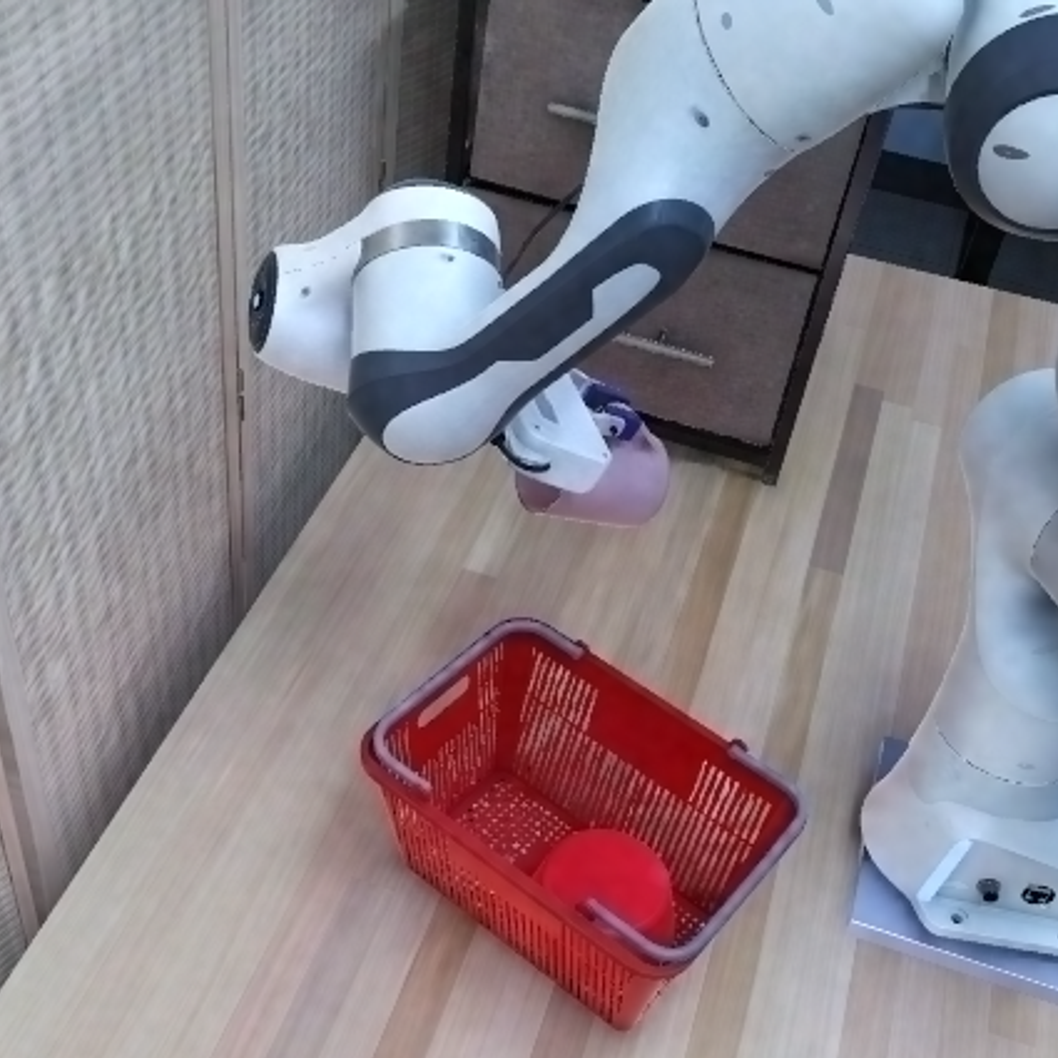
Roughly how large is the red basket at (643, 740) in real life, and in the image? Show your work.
Physical size ≈ 27.7 cm
Edges: (421, 684), (726, 923)
Size in the image = sqrt((726 - 421)^2 + (923 - 684)^2) = 387 px
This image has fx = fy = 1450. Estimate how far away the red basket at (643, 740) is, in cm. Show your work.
Distance = focal length * physical size / size in the image = 1450 * 27.7 / 387 = 103.8 cm
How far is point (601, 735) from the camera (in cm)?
111.8
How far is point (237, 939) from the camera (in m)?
1.064
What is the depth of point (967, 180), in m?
0.668
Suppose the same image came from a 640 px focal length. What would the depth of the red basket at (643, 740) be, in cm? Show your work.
Distance = focal length * physical size / size in the image = 640 * 27.7 / 387 = 45.8 cm
